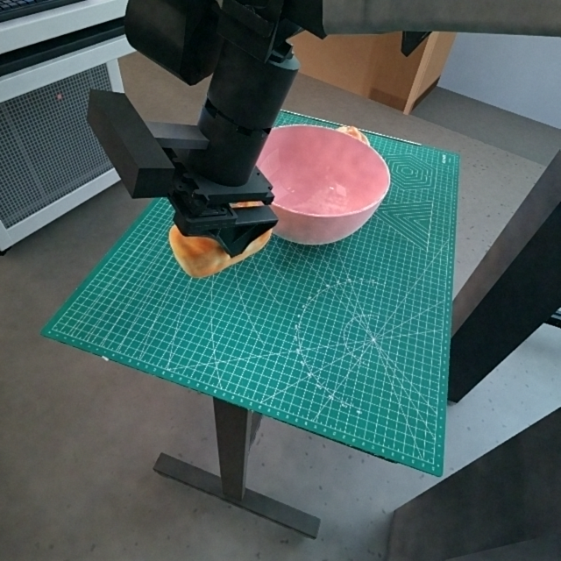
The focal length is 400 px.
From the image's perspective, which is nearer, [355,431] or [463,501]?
[355,431]

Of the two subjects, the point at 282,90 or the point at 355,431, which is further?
the point at 355,431

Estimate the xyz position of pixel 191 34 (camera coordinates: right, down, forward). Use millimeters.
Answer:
(-60, -167, 272)

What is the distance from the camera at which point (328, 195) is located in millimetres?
619

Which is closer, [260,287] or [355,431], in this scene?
[355,431]

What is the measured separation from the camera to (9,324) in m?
1.261

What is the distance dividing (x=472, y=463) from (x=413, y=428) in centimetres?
36.7

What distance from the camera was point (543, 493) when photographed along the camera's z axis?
1.572ft

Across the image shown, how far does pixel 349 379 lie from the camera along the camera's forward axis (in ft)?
1.456

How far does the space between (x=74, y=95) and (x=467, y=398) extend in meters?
1.608

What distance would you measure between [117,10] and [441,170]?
35.42 inches

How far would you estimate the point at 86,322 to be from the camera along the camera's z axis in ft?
1.510

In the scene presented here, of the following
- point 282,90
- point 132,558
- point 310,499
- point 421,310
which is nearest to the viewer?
point 282,90

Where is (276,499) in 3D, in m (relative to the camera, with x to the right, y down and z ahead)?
(-0.010, 0.555, 1.017)

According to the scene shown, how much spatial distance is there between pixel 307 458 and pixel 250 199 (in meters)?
0.924

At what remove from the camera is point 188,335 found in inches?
18.16

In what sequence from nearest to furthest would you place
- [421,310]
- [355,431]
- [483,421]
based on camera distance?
1. [355,431]
2. [421,310]
3. [483,421]

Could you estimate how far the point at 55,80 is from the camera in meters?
0.970

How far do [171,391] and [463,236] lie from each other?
4.390 ft

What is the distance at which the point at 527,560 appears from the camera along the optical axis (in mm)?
531

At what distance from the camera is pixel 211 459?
1.063 metres

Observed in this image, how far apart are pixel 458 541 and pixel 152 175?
0.721 m

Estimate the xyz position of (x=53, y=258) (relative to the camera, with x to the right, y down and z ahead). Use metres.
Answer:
(-0.821, -0.081, 1.446)
